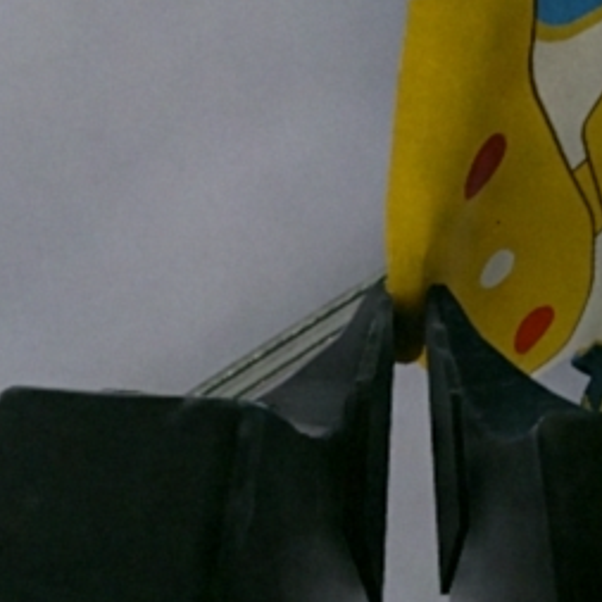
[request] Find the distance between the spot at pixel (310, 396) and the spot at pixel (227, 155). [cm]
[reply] 25.7 centimetres
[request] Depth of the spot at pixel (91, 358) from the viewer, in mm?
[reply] 346 millimetres
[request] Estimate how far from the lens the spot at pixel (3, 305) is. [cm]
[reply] 29.6 centimetres
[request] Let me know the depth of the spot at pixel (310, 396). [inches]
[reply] 3.1 inches
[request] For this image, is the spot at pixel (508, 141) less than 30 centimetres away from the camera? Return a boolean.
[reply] true
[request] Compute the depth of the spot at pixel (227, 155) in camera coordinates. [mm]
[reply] 316 millimetres
